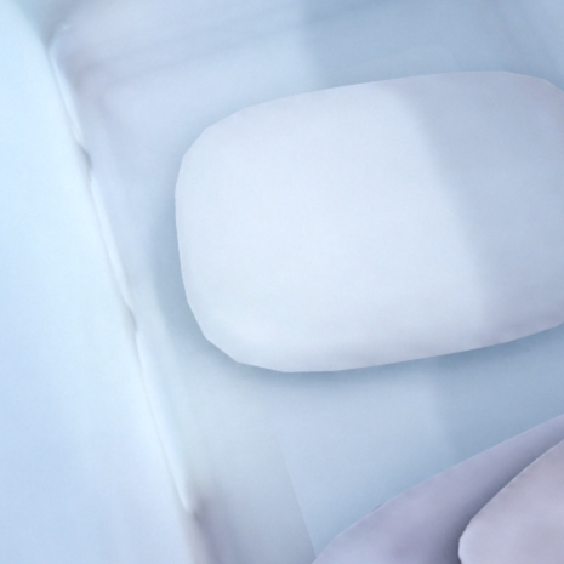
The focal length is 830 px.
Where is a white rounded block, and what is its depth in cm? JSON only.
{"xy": [286, 257], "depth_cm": 34.0}
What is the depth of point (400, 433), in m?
0.373
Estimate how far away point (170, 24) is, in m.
0.418
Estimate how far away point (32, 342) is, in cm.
22.5
